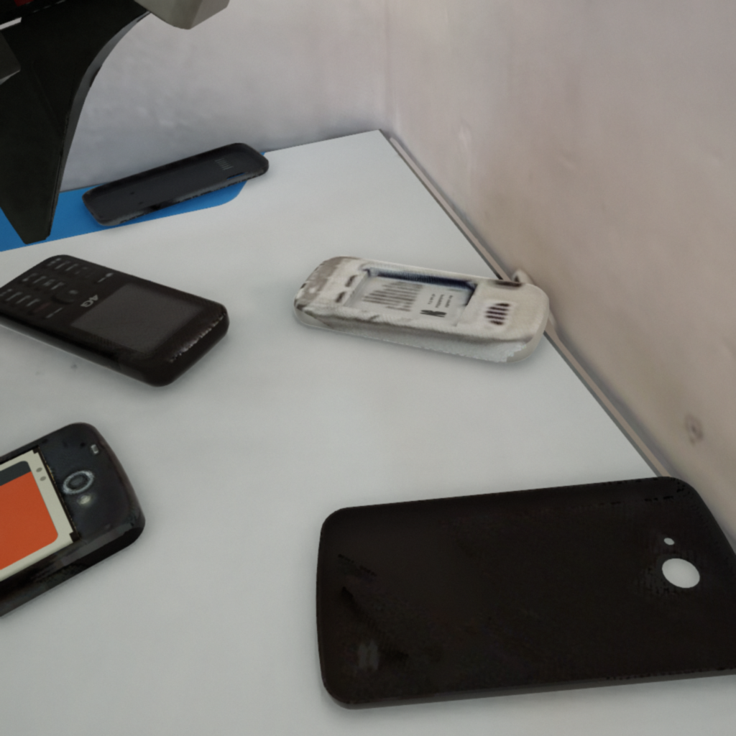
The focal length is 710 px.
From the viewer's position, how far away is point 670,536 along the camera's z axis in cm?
23.7

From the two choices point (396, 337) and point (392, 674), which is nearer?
point (392, 674)

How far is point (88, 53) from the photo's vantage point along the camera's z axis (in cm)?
26.0

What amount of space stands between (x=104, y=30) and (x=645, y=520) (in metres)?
0.257

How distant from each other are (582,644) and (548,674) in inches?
0.57

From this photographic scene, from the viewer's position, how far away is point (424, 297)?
0.342m

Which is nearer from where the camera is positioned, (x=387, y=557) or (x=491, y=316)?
(x=387, y=557)

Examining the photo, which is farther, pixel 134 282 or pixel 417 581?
pixel 134 282

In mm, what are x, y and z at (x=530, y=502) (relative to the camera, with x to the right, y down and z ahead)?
(57, 48, 251)

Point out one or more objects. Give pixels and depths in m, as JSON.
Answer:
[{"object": "black open back phone", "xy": [94, 492], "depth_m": 0.261}, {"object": "white open phone", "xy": [387, 313], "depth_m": 0.335}, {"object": "black keypad phone", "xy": [106, 299], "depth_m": 0.350}, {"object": "black back cover", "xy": [434, 589], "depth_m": 0.230}]

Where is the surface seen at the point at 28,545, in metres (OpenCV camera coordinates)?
(-0.118, 0.062, 0.246)

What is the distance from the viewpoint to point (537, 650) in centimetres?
21.1

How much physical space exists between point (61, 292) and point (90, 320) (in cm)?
3.4

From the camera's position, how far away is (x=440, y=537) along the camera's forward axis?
0.802 ft

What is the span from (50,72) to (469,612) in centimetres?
24.5

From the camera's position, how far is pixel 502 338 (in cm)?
30.7

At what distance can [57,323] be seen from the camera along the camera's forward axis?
33.8 centimetres

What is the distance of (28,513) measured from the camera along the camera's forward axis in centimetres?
25.7
